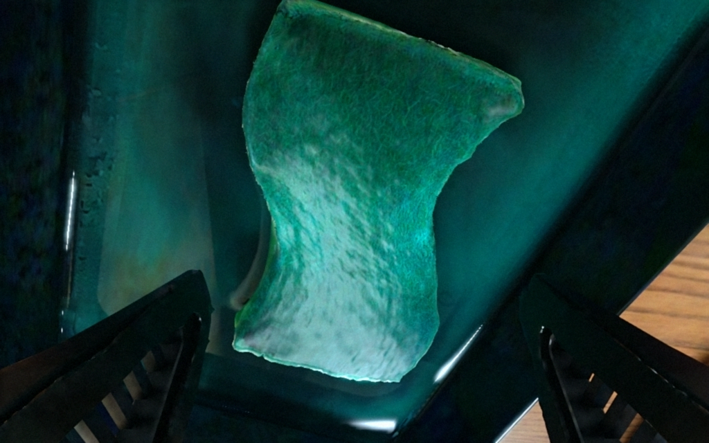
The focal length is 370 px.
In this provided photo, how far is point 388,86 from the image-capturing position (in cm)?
9.5

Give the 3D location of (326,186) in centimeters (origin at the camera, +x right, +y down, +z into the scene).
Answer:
(-0.8, -1.0, 10.6)

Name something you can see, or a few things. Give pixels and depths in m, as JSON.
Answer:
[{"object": "green wavy sponge", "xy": [356, 205], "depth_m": 0.109}]

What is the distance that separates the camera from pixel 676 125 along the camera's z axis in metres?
0.108

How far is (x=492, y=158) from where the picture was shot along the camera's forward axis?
12.6 centimetres

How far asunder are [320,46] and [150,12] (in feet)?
0.183

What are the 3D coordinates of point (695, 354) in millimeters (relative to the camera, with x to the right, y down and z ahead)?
(165, 64, 179)

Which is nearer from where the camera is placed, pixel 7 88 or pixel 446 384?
pixel 7 88

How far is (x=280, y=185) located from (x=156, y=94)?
52 millimetres

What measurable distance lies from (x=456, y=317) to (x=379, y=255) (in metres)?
0.062

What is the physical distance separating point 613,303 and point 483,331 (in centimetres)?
5.8

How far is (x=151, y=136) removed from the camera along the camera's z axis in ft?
0.405

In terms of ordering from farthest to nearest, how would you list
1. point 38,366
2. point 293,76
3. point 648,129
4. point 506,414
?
1. point 506,414
2. point 648,129
3. point 293,76
4. point 38,366

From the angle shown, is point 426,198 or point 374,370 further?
point 374,370

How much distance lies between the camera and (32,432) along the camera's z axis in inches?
1.90

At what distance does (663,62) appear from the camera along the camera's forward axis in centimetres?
11.2

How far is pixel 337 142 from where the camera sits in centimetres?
10.0

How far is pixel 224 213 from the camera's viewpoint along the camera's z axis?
0.448ft
